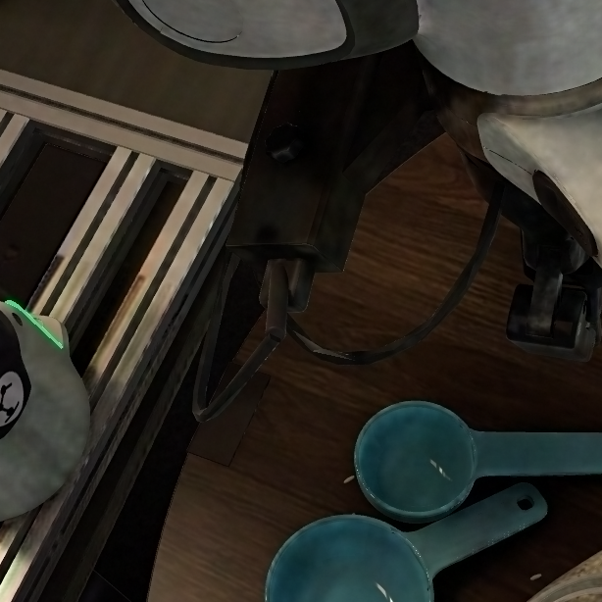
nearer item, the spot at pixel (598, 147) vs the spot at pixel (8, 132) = The spot at pixel (598, 147)
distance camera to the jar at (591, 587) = 51.6 centimetres
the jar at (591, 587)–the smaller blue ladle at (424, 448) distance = 18.6 centimetres
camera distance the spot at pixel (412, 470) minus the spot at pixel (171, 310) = -31.9 centimetres
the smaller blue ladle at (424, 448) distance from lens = 69.3 centimetres
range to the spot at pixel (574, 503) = 67.0 centimetres
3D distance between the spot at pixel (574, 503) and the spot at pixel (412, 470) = 8.4 centimetres
